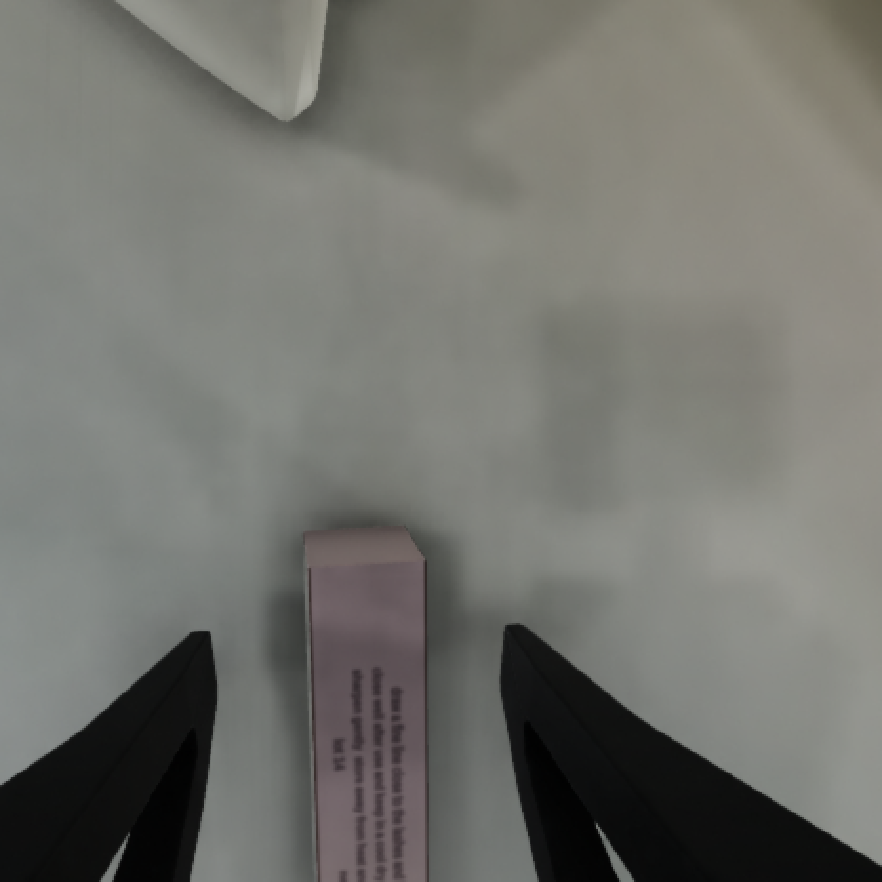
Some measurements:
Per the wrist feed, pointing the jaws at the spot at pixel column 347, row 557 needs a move up.
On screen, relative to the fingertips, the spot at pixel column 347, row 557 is higher.
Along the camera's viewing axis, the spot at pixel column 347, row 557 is 5in out.
